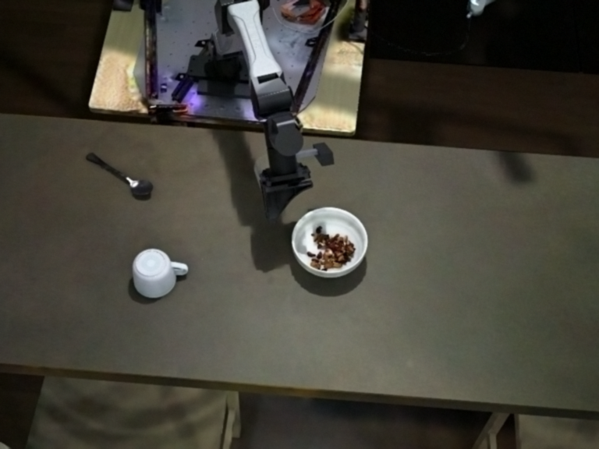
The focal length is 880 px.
width of the white cup at (157,277)? [metres] A rough figure will do.
Around 0.1 m
What's the depth to the white cup at (157,277)? [metres] A rough figure will do.
Around 1.8 m
Measured side to side, is the white bowl at (331,225) larger than 0.09 m? (Y/N)
Y
Range to the metal spoon? [metres] A rough figure will do.
Around 2.0 m
Estimate depth: the white bowl at (331,225). [metres] A rough figure will do.
Around 2.0 m
